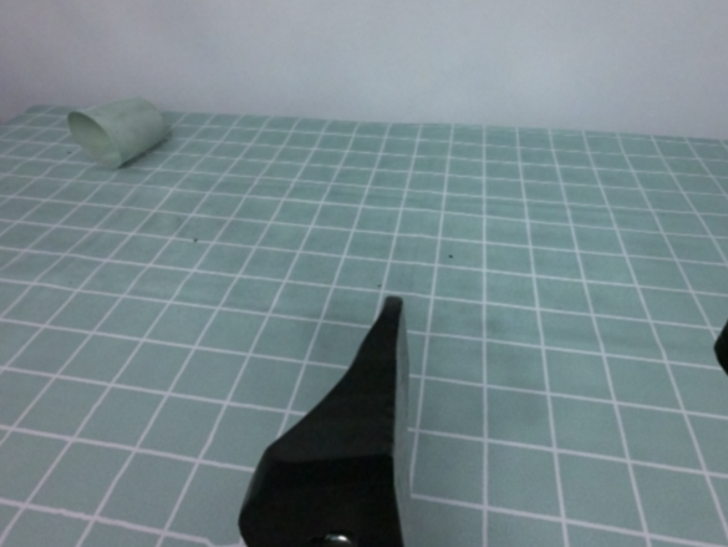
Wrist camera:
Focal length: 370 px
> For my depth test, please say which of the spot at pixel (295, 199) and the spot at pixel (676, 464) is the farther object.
The spot at pixel (295, 199).
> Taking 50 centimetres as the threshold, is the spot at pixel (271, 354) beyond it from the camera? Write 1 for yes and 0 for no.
0
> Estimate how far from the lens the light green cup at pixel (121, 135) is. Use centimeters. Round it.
48 centimetres.
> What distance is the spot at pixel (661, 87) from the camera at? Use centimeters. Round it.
43 centimetres.
